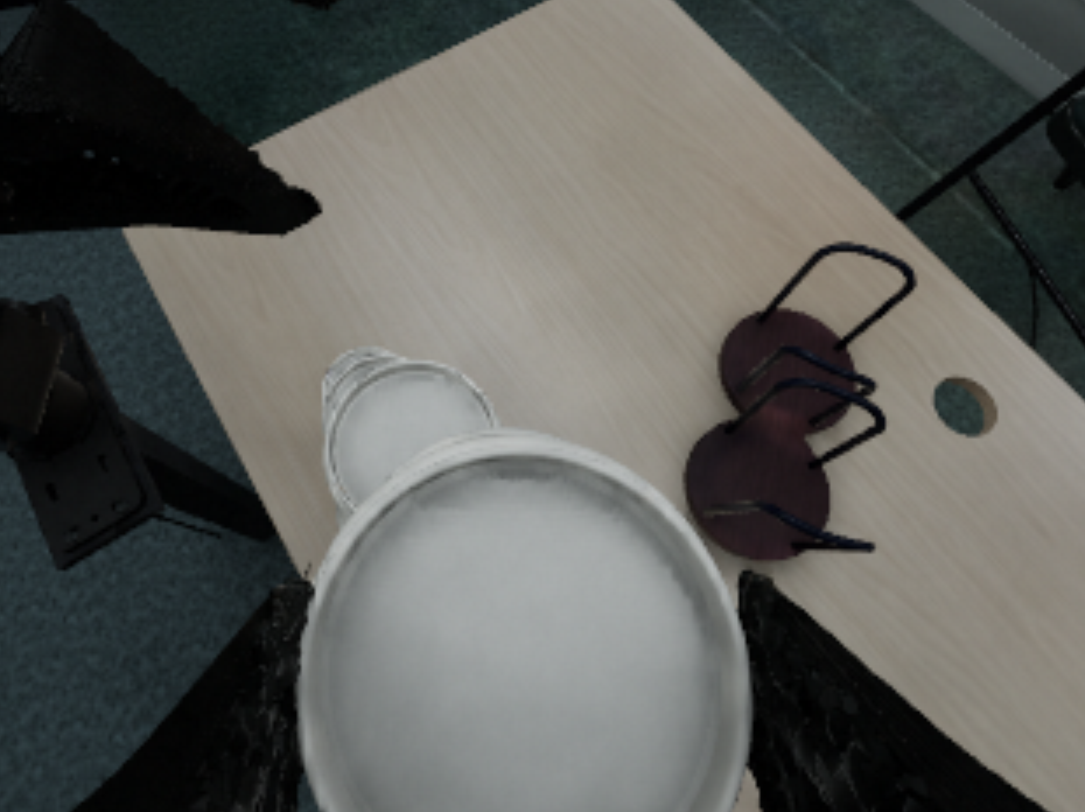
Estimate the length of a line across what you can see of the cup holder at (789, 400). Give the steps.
Actual span ≈ 23.1 cm
Opposite edges: (770, 563), (820, 248)
Span in the image = √((820 − 770)² + (563 − 248)²) = 319 px
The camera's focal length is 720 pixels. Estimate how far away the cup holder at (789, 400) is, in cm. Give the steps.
Depth = focal length × actual span ÷ span in the image = 720 × 23.1 ÷ 319 = 52.1 cm
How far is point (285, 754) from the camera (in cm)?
8.6
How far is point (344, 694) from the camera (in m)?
0.10
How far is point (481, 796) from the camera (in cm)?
9.4
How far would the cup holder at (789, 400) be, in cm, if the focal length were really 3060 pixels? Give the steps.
Depth = focal length × actual span ÷ span in the image = 3060 × 23.1 ÷ 319 = 221.6 cm
